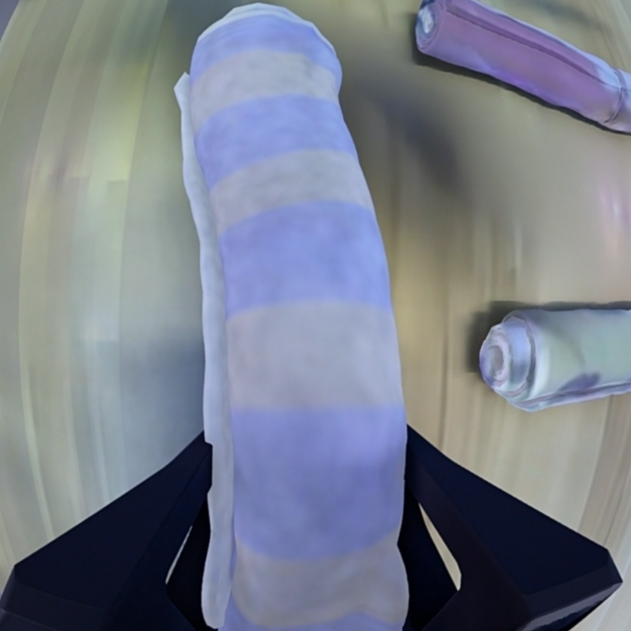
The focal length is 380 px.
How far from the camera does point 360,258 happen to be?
8.3 cm

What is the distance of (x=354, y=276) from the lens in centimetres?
8.1

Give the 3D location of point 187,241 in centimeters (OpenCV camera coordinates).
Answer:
(-5.7, -3.4, 16.0)

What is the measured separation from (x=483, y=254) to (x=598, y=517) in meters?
0.198

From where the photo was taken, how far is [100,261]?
0.157 meters

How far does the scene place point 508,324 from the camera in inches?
5.65

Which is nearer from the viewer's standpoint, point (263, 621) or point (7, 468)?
point (263, 621)

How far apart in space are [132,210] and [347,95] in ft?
0.387

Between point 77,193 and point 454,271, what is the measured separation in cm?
18.9

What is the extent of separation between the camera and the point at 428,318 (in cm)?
16.7

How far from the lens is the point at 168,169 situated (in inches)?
6.24

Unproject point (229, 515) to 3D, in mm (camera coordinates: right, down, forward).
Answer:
(-22, 51, 85)

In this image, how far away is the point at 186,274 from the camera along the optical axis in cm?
16.0

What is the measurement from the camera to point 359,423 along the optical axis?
7.3cm

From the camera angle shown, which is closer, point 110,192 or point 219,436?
point 219,436

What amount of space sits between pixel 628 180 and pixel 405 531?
250 mm

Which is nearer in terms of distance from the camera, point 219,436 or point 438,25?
point 219,436
